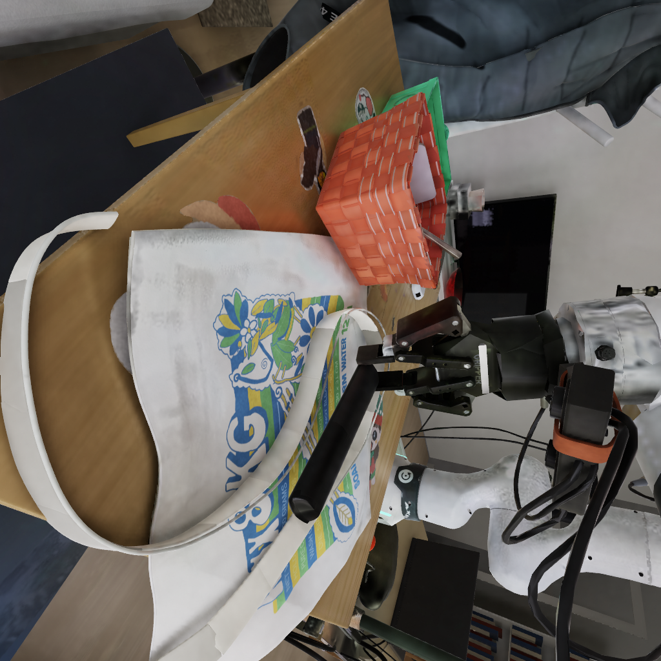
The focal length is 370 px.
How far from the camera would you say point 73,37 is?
0.822 m

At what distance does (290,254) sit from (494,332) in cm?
18.2

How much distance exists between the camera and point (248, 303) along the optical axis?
0.252 m

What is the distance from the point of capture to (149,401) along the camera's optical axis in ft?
0.617

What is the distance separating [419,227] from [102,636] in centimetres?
156.4

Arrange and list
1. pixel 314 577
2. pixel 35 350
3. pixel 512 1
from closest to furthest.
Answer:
pixel 35 350 < pixel 314 577 < pixel 512 1

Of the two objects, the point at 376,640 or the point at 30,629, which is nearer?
the point at 30,629

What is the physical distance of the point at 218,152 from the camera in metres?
0.229

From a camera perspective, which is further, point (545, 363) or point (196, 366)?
point (545, 363)

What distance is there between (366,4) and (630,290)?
3.635 ft

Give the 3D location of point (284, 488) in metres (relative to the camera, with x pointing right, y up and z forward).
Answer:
(-0.038, -0.128, 0.298)

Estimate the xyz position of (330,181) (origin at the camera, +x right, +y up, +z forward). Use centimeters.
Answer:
(0.0, 13.0, 31.8)

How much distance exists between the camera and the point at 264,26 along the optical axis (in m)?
1.625

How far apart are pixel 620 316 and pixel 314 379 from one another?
0.238 m

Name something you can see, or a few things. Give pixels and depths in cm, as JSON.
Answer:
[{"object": "red basket", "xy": [381, 199], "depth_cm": 28.0}]

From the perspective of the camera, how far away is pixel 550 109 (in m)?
0.605

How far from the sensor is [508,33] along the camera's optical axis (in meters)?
0.549

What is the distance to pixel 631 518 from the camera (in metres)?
0.619
